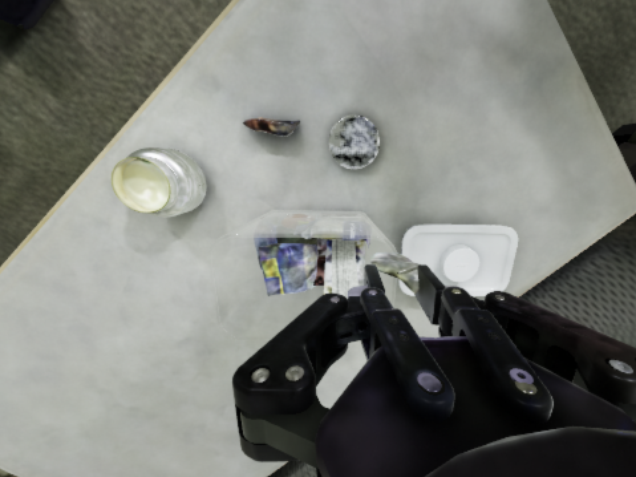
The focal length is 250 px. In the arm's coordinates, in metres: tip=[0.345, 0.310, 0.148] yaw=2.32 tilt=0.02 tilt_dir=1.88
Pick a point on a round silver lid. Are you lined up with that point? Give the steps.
Round silver lid: at (363, 142)
Going straight down, the gripper lands at: (369, 225)
Error right in the picture ≈ -0.006 m
Error up in the picture ≈ 0.097 m
Picture right, in the arm's axes = (cos(yaw), sin(yaw)) = (cos(2.32), sin(2.32)) = (-0.681, 0.732)
Picture up, in the arm's axes = (-sin(yaw), cos(yaw)) = (-0.732, -0.681)
Move = error right × picture right + error up × picture up = -0.006 × (-0.681, 0.732) + 0.097 × (-0.732, -0.681) = (-0.067, -0.070) m
Goal = tip + move = (0.345, 0.310) + (-0.067, -0.070) = (0.278, 0.240) m
Distance to move = √((-0.067)² + (-0.070)²) = 0.097 m
Lined up (within 0.02 m)? 0.097 ≥ 0.02, so no
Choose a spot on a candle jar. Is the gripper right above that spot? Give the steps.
Candle jar: at (156, 169)
Going straight down, the gripper lands at: (369, 225)
Error right in the picture ≈ -0.238 m
Error up in the picture ≈ 0.063 m
Picture right, in the arm's axes = (cos(yaw), sin(yaw)) = (cos(2.32), sin(2.32)) = (-0.681, 0.732)
Picture up, in the arm's axes = (-sin(yaw), cos(yaw)) = (-0.732, -0.681)
Move = error right × picture right + error up × picture up = -0.238 × (-0.681, 0.732) + 0.063 × (-0.732, -0.681) = (0.116, -0.217) m
Goal = tip + move = (0.345, 0.310) + (0.116, -0.217) = (0.461, 0.093) m
Distance to move = √(0.116² + (-0.217)²) = 0.246 m
Lined up (within 0.02 m)? 0.246 ≥ 0.02, so no
